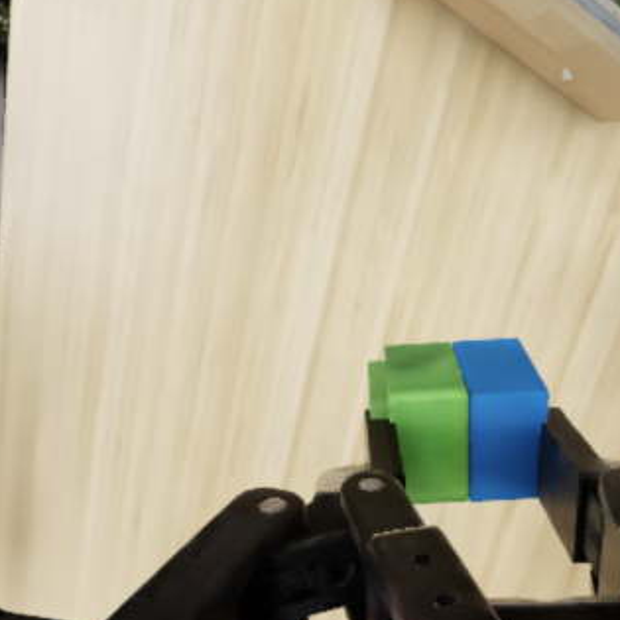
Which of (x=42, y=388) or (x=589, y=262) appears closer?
(x=589, y=262)

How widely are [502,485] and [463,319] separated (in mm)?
177

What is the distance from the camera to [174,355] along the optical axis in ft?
1.125

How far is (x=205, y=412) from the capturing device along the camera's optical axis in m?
0.352

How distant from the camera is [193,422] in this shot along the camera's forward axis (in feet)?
1.164

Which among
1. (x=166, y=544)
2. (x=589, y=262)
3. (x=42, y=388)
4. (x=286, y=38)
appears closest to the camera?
(x=286, y=38)

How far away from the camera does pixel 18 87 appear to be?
30.6cm

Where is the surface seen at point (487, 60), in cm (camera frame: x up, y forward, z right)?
(11.6, 28.7, 8.3)

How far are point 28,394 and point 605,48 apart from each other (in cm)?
32.1

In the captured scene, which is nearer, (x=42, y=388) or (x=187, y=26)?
(x=187, y=26)

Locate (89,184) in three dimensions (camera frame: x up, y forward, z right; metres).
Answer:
(0.061, 0.318, -0.105)

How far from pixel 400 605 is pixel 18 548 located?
0.370m

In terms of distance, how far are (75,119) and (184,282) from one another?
0.090m

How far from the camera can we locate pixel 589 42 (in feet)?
0.698

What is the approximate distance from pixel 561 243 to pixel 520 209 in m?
0.028

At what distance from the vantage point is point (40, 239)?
328 mm

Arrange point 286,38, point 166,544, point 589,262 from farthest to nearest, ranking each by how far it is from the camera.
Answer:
point 166,544
point 589,262
point 286,38

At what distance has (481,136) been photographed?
29.7 centimetres

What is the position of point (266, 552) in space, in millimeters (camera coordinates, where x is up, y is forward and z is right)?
(-41, 106, -7)

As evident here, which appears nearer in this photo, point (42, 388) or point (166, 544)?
point (42, 388)

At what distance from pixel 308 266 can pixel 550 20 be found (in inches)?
6.22

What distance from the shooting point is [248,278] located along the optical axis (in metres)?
0.327

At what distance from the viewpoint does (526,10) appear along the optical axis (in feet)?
0.734
